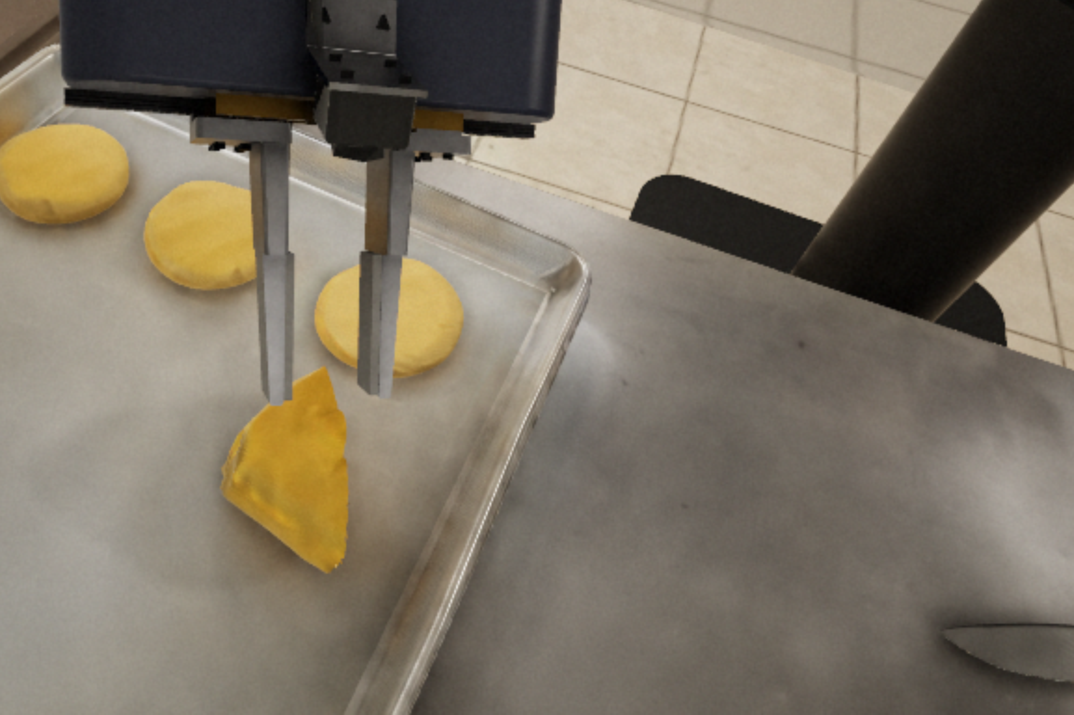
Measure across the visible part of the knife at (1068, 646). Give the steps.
Actual size: about 3.0 cm
Endpoints: (1065, 681), (1071, 625)
Size in pixels = sqrt((1071 - 1065)^2 + (681 - 625)^2) = 56 px
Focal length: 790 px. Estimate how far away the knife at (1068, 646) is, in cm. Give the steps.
Distance from the camera = focal length * actual size / size in pixels = 790 * 3.0 / 56 = 42.3 cm
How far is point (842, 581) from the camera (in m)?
0.425
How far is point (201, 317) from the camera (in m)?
0.440
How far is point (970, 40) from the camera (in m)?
0.682
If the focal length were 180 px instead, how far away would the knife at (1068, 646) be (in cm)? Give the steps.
Distance from the camera = focal length * actual size / size in pixels = 180 * 3.0 / 56 = 9.6 cm
